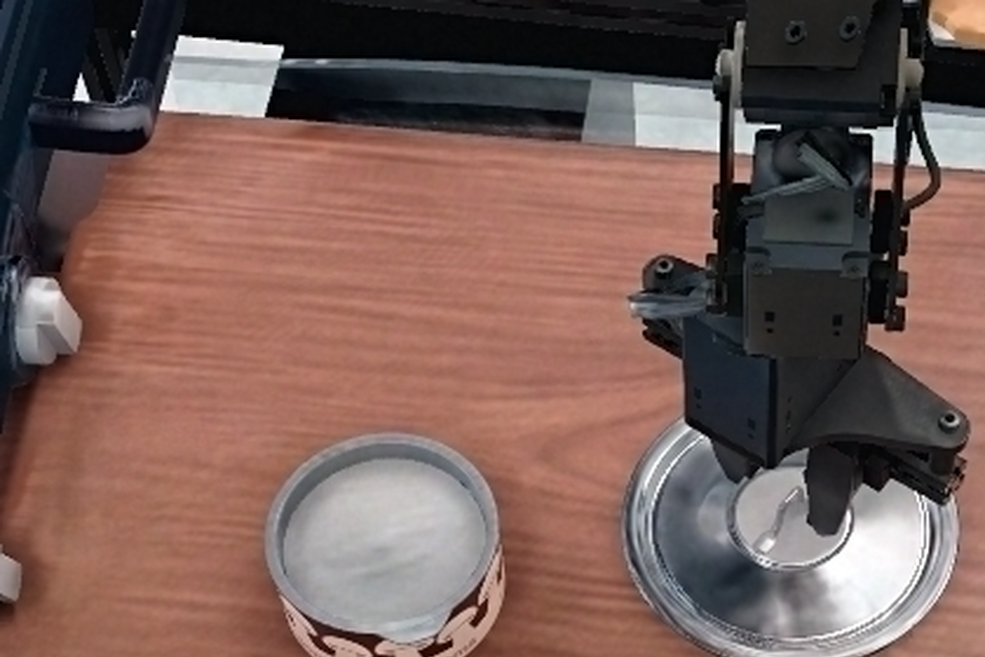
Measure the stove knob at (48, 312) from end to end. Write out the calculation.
Actual size ≈ 2.6 cm
Opposite edges: (48, 279), (48, 363)
Size in pixels = 363 - 279 = 84 px
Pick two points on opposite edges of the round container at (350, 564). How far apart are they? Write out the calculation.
Actual size ≈ 6.6 cm
Opposite edges: (267, 558), (501, 558)
Size in pixels = 501 - 267 = 234 px
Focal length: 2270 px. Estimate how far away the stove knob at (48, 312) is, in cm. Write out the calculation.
Distance = focal length · actual size / size in pixels = 2270 · 2.6 / 84 = 70.3 cm
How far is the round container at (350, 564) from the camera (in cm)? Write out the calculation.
Distance = focal length · actual size / size in pixels = 2270 · 6.6 / 234 = 64.0 cm
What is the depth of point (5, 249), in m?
0.71
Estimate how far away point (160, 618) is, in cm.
67.0
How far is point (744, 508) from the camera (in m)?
0.67
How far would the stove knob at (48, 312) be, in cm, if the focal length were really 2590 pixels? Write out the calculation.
Distance = focal length · actual size / size in pixels = 2590 · 2.6 / 84 = 80.2 cm
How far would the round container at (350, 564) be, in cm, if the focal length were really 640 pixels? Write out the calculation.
Distance = focal length · actual size / size in pixels = 640 · 6.6 / 234 = 18.1 cm
